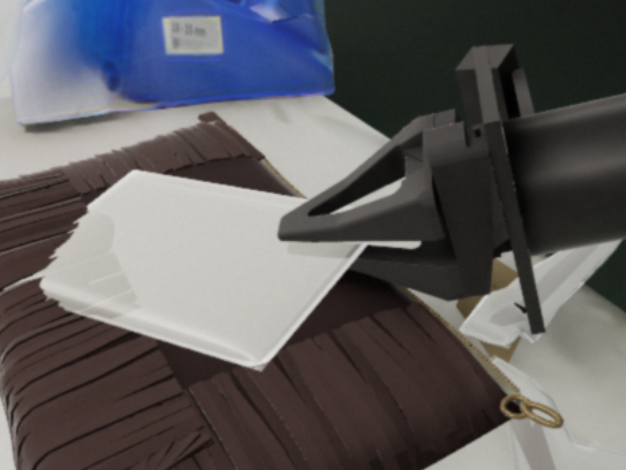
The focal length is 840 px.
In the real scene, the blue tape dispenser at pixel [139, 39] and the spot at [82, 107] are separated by 0.061 m, point to point.
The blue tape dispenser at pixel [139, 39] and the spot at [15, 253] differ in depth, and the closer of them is the spot at [15, 253].
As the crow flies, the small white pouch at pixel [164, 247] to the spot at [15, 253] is 0.074 m.
